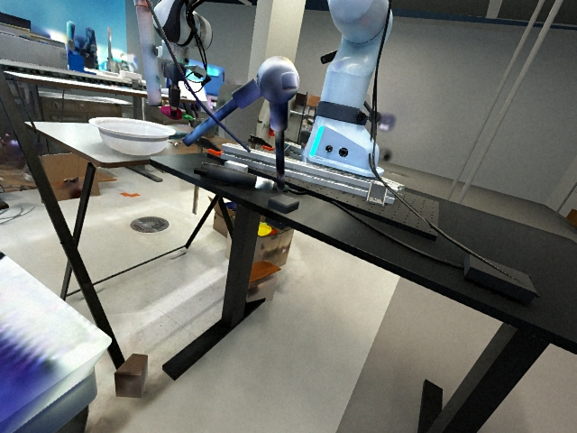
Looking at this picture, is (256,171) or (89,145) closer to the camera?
(256,171)

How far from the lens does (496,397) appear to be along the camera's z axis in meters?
0.629

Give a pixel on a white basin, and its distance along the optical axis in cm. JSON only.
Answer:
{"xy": [140, 142], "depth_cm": 69.8}

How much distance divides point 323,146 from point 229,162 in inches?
9.25

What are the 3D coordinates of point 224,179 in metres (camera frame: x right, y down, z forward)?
(-0.134, -0.079, 0.561)

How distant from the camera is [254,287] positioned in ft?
3.991

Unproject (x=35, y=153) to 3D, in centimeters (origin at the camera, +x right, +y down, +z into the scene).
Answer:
(-77.0, -19.1, 80.9)

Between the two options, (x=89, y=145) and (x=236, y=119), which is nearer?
(x=89, y=145)

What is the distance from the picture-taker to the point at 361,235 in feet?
1.562

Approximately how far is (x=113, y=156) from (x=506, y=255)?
0.939 metres

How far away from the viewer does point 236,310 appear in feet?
3.521

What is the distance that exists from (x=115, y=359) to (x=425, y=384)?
1.124 meters

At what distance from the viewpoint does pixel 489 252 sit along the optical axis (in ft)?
1.738

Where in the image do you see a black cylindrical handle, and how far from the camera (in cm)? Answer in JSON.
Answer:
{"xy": [224, 177], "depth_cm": 55.9}

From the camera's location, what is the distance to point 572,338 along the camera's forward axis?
0.325 meters

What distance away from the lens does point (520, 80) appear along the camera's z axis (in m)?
1.310

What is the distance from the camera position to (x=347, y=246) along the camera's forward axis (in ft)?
1.432

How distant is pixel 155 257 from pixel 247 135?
5.933 ft

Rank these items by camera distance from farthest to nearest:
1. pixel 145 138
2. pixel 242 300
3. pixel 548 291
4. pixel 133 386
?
pixel 242 300 > pixel 133 386 > pixel 145 138 > pixel 548 291
